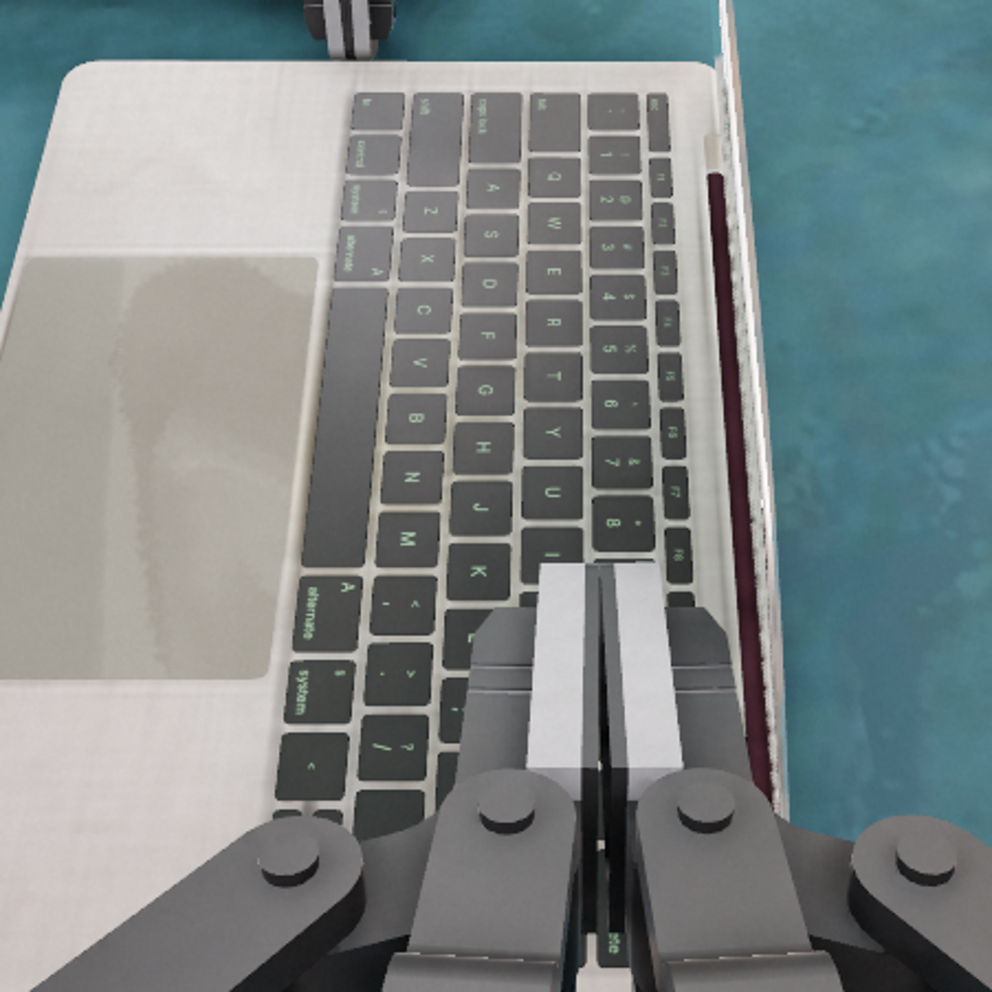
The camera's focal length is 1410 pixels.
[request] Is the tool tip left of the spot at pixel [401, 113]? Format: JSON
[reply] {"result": false}
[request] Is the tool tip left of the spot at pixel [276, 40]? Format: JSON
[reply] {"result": false}
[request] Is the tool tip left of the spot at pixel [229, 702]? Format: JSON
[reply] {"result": false}
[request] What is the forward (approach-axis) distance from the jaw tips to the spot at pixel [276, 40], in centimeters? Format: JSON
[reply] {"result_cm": 36.5}
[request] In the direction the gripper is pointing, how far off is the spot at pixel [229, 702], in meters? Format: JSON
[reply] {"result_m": 0.136}
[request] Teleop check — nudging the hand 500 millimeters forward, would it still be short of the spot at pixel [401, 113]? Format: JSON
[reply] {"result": false}
